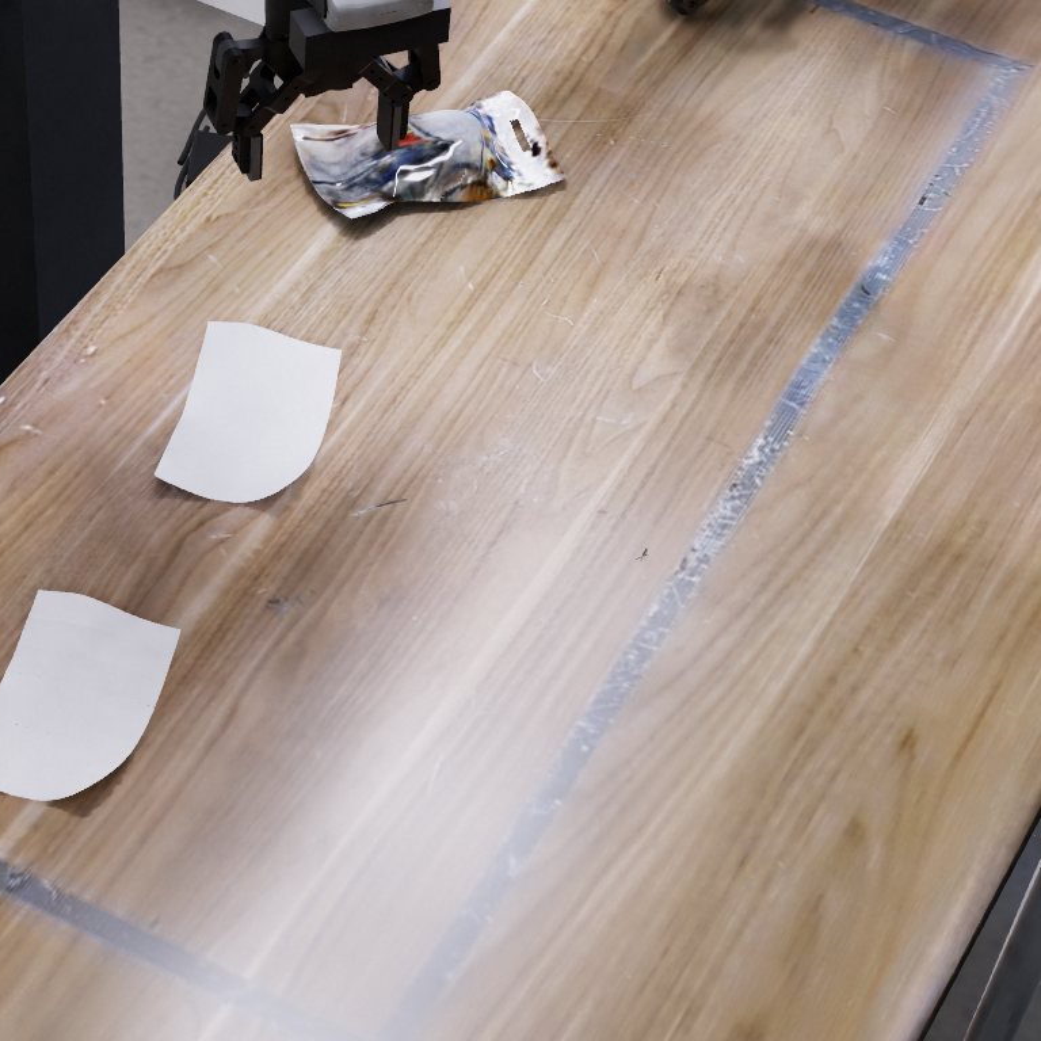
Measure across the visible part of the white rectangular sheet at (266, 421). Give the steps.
Real span ≈ 9.8 cm
Endpoints: (188, 393), (321, 441)
Span in the image = √((321 - 188)² + (441 - 393)²) = 141 px
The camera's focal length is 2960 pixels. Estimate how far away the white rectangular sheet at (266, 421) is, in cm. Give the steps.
Distance from the camera = focal length × real span / span in the image = 2960 × 9.8 / 141 = 205.7 cm
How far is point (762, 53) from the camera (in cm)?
228.5
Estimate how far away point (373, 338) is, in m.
2.052
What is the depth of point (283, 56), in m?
1.780
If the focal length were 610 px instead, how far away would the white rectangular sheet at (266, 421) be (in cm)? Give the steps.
Distance from the camera = focal length × real span / span in the image = 610 × 9.8 / 141 = 42.4 cm
